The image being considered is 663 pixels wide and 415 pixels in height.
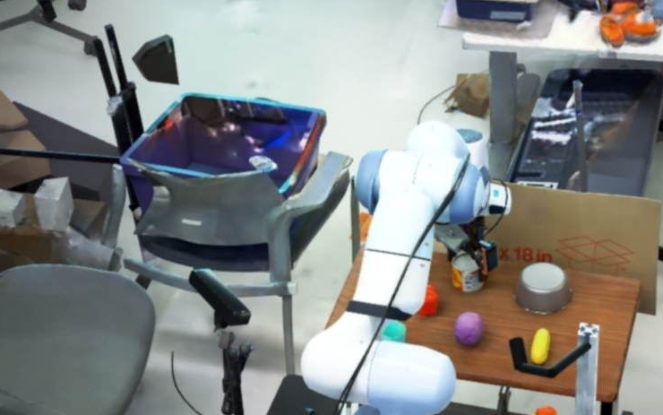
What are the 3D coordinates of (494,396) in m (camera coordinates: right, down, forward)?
(0.417, 0.484, 4.197)

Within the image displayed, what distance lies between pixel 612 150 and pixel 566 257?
1.090 m

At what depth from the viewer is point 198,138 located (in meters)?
4.219

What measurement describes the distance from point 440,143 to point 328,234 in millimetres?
1989

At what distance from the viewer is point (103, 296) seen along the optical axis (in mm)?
3810

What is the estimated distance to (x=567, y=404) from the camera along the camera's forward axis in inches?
163.64

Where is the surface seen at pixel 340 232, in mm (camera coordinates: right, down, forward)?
(25, 73, 4762)

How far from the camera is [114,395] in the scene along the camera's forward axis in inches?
140.67

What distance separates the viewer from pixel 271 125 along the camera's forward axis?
13.533 ft

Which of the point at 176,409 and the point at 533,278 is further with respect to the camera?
the point at 176,409

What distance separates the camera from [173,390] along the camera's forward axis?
4.300 metres

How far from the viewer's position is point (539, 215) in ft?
11.160

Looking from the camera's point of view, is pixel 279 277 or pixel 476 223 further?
pixel 279 277

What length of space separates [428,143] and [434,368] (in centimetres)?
41.1

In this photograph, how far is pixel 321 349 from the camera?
264.7 cm

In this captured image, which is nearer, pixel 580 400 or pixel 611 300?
pixel 580 400

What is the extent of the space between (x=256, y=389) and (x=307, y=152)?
0.711 m
